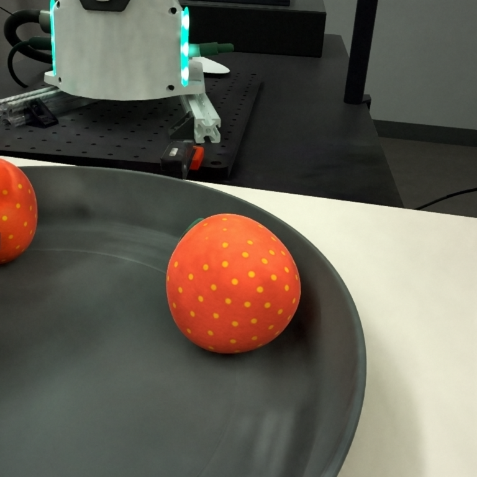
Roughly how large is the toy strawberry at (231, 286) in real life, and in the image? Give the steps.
Physical span ≈ 4.9 cm
Endpoints: (201, 347), (262, 225)
Span in pixels = √((262 - 201)² + (347 - 225)²) = 136 px
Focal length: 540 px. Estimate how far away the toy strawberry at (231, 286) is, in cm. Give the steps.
Depth = focal length × physical span / span in pixels = 540 × 4.9 / 136 = 19.5 cm
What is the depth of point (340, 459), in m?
0.125
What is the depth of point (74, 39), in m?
0.559
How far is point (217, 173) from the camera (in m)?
0.498
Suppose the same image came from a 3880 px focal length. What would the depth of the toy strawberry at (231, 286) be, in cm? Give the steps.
Depth = focal length × physical span / span in pixels = 3880 × 4.9 / 136 = 139.8 cm
